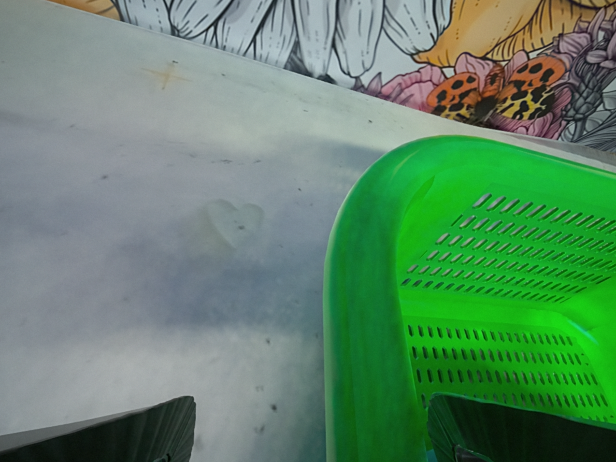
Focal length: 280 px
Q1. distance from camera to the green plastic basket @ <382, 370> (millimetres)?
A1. 48 millimetres

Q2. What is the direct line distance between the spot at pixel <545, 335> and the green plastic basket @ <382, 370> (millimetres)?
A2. 213 millimetres

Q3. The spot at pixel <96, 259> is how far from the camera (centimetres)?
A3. 13.5 centimetres

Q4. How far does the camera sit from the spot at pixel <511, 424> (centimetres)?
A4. 4.5 centimetres

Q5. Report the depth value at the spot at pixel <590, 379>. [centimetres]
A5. 18.2 centimetres

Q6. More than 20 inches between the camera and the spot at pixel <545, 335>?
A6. no

